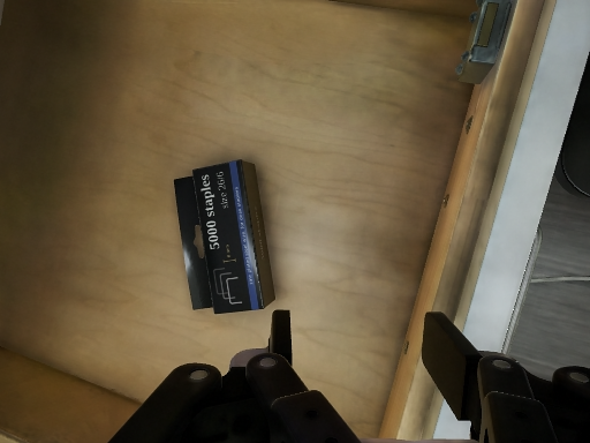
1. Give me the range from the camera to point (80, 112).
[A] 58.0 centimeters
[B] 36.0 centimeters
B
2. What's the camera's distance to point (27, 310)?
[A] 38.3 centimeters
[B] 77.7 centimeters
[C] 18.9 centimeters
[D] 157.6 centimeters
A
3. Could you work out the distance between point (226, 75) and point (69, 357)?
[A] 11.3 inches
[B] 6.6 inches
A
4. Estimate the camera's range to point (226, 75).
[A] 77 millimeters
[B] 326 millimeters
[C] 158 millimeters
B
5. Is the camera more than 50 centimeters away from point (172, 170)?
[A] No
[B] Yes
A
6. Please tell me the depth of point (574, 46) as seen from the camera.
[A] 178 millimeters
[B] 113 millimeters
A
